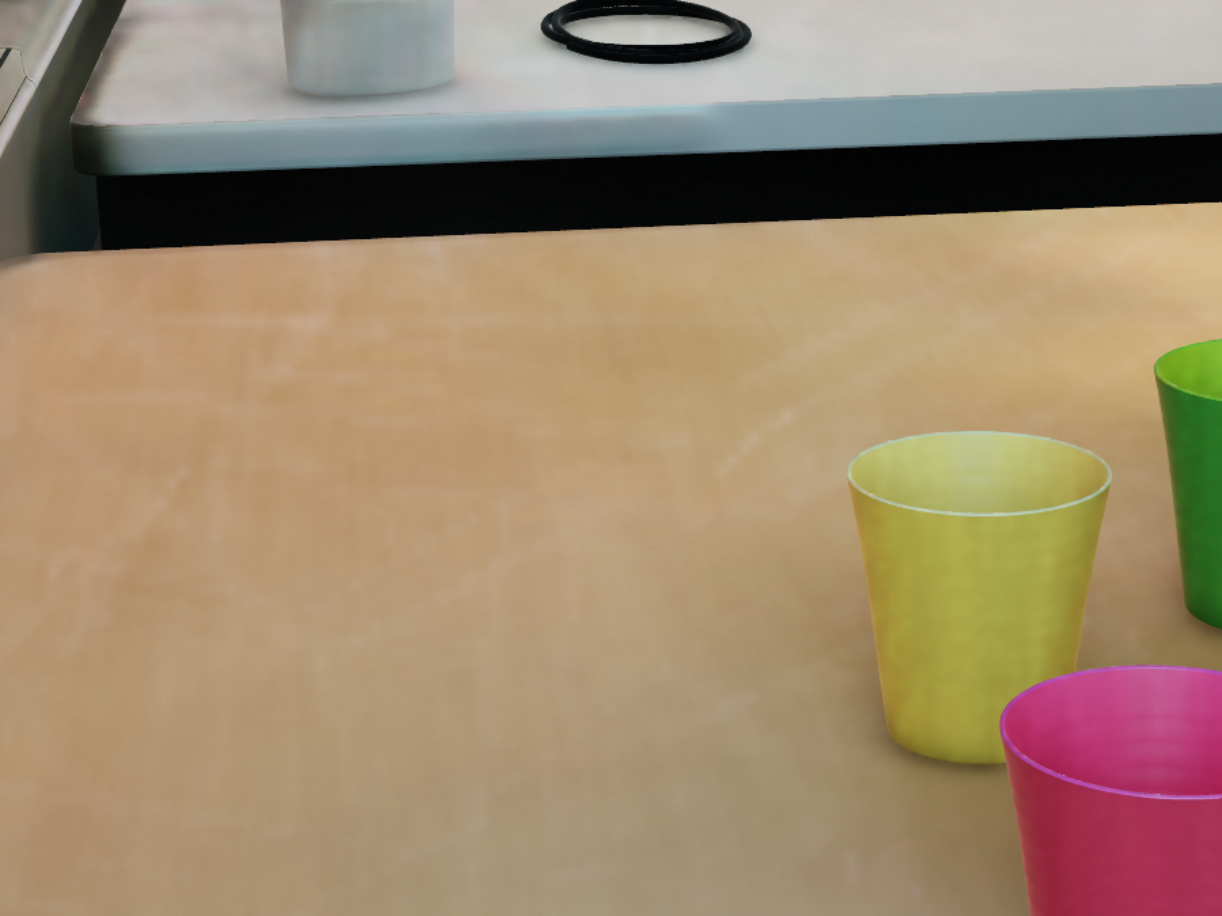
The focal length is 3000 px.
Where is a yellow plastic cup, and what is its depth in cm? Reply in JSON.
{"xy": [1003, 551], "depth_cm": 84.4}
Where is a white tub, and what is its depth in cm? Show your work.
Location: (332, 29)
Edge pixels: (283, 30), (455, 30)
Apparent size = 455 − 283 = 172 px
Real size ≈ 10.8 cm
Distance = focal length × real size ÷ apparent size = 3000 × 10.8 ÷ 172 = 188.4 cm
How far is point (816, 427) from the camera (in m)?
1.188
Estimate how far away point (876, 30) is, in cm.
202.3
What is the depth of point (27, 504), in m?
1.131
